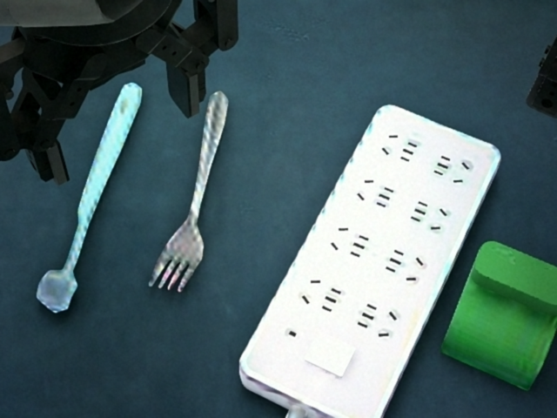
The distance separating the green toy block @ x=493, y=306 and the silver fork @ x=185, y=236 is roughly 21.2 centimeters.
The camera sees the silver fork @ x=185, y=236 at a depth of 73.0 centimeters.
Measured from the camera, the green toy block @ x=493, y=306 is 67.5 centimeters away.
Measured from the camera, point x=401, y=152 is 74.5 centimeters away.
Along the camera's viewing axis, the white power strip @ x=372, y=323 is 67.5 centimeters out.
